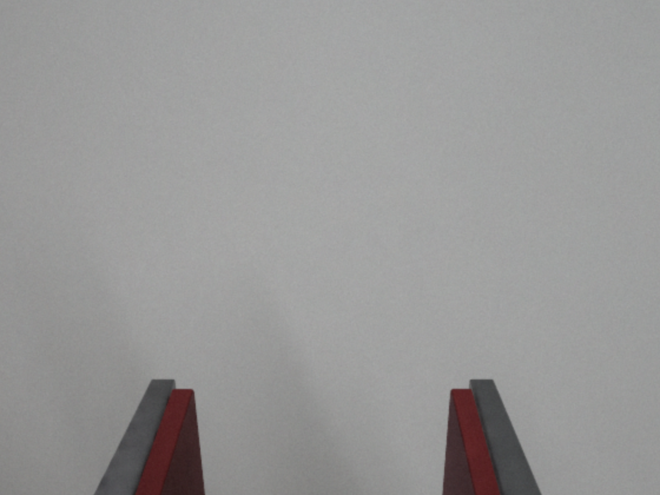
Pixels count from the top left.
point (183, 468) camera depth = 10.0 cm
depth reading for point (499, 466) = 9.0 cm
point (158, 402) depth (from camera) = 10.3 cm
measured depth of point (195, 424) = 10.8 cm
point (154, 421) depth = 9.9 cm
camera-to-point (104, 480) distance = 8.9 cm
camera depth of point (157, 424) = 9.9 cm
